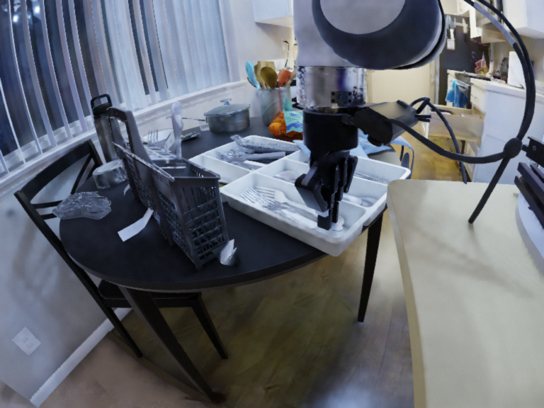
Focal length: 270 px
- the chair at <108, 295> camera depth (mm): 724
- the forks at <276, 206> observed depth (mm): 464
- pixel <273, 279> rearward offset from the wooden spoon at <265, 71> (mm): 421
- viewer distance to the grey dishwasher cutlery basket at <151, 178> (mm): 385
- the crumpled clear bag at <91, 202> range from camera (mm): 586
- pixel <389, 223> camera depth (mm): 1603
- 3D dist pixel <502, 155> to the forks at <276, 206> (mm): 364
